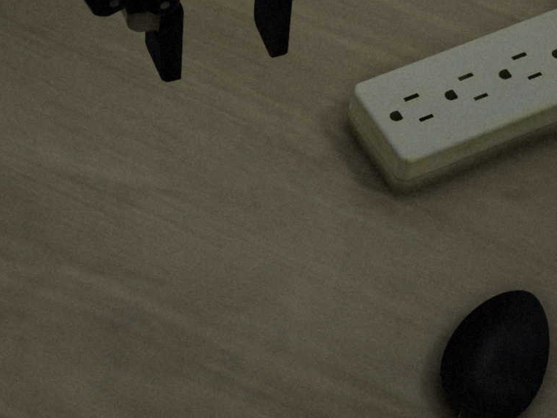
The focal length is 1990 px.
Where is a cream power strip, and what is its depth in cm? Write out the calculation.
Location: (434, 143)
Edge pixels: (445, 50), (487, 160)
Size in the image = sqrt((487 - 445)^2 + (160 - 50)^2) = 118 px
Real size: about 5.3 cm
Distance = focal length * real size / size in the image = 1990 * 5.3 / 118 = 89.4 cm
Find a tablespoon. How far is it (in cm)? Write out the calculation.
Location: (516, 326)
Edge pixels: (443, 354), (548, 354)
Size in the image = 548 - 443 = 105 px
Real size: about 4.5 cm
Distance = focal length * real size / size in the image = 1990 * 4.5 / 105 = 85.3 cm
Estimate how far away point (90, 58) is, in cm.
93.2
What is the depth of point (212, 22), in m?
0.95
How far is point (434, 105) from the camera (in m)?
0.89
